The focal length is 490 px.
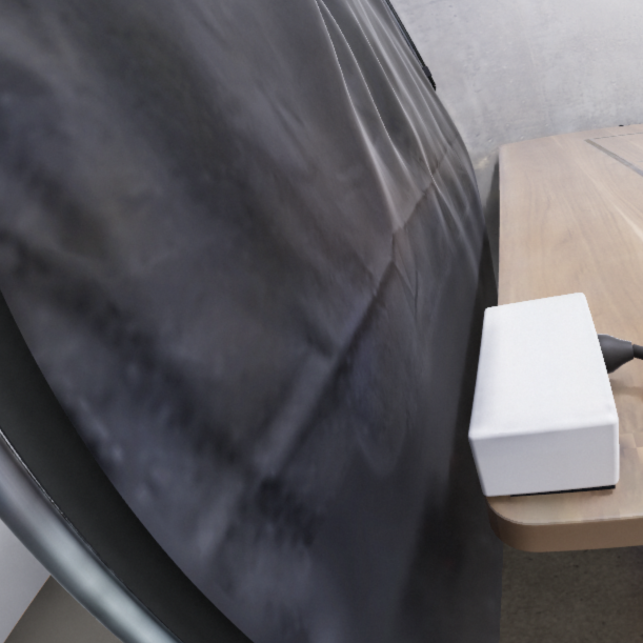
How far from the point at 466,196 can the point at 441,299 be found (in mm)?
523

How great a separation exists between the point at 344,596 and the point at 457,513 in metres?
0.263

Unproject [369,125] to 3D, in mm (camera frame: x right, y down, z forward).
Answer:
(57, -245, 571)

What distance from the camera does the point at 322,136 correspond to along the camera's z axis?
362 millimetres

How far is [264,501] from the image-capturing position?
20.2cm

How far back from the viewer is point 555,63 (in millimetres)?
1252

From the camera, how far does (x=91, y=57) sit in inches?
5.84

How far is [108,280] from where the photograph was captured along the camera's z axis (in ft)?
0.492

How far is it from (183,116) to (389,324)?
24.4cm

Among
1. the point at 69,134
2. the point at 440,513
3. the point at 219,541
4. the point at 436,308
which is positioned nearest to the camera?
the point at 69,134

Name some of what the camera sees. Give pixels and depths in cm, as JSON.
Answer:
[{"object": "white box", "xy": [550, 387], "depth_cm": 21.9}]

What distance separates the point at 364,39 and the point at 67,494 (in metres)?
0.779

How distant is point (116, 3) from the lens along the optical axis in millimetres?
162

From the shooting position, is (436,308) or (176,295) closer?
(176,295)

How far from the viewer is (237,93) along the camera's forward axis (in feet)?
0.803

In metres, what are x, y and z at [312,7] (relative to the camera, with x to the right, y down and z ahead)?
(-0.012, -0.285, 0.377)

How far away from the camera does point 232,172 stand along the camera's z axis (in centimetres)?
22.0

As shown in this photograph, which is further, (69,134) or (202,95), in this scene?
(202,95)
